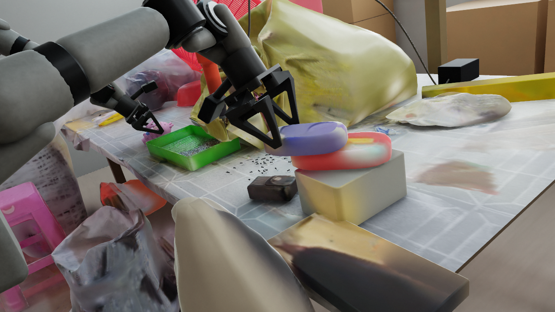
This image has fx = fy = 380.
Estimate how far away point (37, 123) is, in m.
0.34
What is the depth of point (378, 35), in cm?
108.8
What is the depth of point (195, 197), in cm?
42.9
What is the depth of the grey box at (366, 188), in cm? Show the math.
Actual size ≈ 16.6 cm
Edges: (300, 202), (406, 180)
Apparent size = √((406 - 300)² + (202 - 180)²) = 108 px
Depth = focal length · actual size / apparent size = 380 · 16.6 / 108 = 58.4 cm
